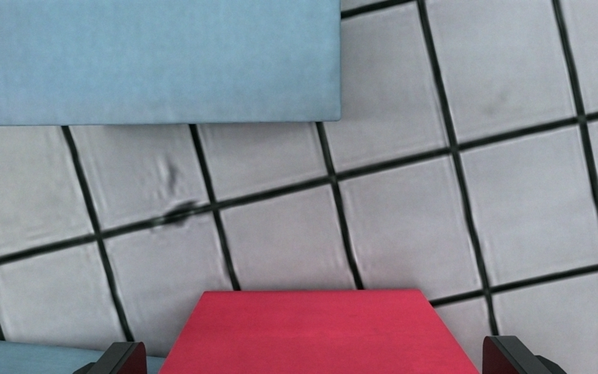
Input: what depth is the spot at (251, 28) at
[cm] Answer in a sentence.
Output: The estimated depth of the spot at (251, 28) from the camera is 9.9 cm.
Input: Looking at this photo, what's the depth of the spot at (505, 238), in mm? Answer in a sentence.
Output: From the lens, the spot at (505, 238) is about 173 mm away.
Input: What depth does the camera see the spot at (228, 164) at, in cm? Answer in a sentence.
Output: Measured from the camera, the spot at (228, 164) is 17.2 cm away.
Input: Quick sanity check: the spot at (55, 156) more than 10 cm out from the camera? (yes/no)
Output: Yes
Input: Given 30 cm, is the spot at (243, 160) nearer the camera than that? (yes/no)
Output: Yes
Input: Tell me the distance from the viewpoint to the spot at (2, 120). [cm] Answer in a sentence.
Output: The spot at (2, 120) is at a depth of 10.1 cm.
